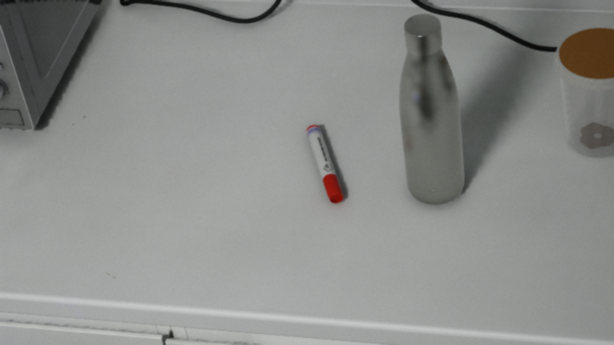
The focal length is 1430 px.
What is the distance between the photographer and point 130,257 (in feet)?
5.61

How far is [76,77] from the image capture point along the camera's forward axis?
1.98 meters

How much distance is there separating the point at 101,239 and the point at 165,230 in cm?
7.9

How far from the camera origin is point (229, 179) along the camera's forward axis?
1.79 meters

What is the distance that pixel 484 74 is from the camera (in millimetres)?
1878

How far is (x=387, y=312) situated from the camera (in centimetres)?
160.1

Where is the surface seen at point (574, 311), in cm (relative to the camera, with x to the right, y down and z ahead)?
(29.3, 15.2, 157.0)

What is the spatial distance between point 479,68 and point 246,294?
1.552ft

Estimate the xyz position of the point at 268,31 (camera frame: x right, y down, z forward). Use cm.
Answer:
(-5.4, -19.7, 200.0)

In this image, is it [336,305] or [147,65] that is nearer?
[336,305]

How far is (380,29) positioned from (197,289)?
51.0cm

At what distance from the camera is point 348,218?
1.72 meters

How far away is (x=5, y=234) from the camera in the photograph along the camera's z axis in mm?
1766

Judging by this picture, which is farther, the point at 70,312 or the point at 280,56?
the point at 280,56

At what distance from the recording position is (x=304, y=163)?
5.889 feet

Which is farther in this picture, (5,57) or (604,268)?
(5,57)

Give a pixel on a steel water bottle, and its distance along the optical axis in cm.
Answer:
[433,154], 165.2 cm

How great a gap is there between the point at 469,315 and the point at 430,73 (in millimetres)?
272
